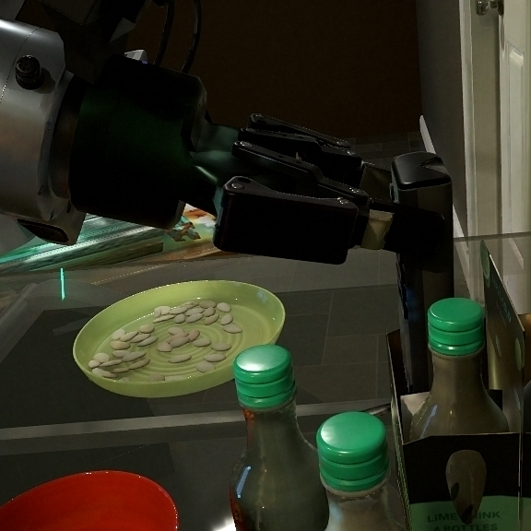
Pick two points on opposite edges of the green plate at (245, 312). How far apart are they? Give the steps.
Actual size ≈ 18.5 cm
Opposite edges: (75, 362), (284, 315)
Size in the image = √((284 − 75)² + (362 − 315)²) = 214 px
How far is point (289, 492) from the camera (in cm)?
32.1
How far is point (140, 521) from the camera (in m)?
0.44
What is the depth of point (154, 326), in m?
0.70
